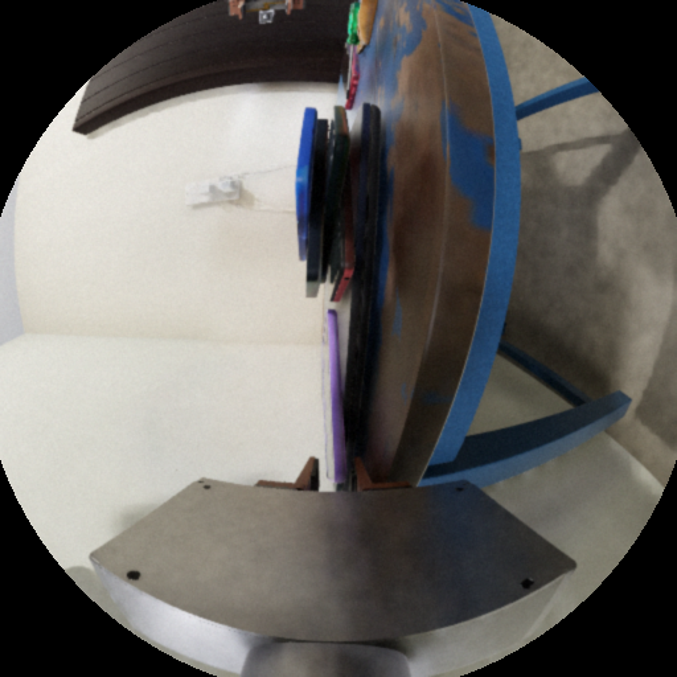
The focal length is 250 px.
Could you work out the distance between the blue phone at pixel column 302, row 191 and the wall socket at pixel column 191, row 191, in centimeters? Tell me briefly. -> Just about 86.9 cm.
Could you work out the distance between the spot at column 579, row 238 and the spot at column 612, row 339, in centimeters? Tell me briefly. -> Just about 32.9 cm.
Could you work out the distance between the spot at column 484, row 419 and the spot at column 593, row 318, in centimeters? Tell me briefly. -> Just about 48.4 cm.
Could you work out the distance between the spot at column 239, row 325 and the spot at column 66, row 340, in centimeters? Tell me briefly. -> Just about 103.5 cm.
Which is further off, the wall socket at pixel column 191, row 191 or the blue phone at pixel column 302, row 191? Tell me briefly. -> The wall socket is deeper.
Say which is nearer to the lens: the spot at column 239, row 325 or the spot at column 579, row 238. Tell me briefly. -> That's the spot at column 579, row 238.
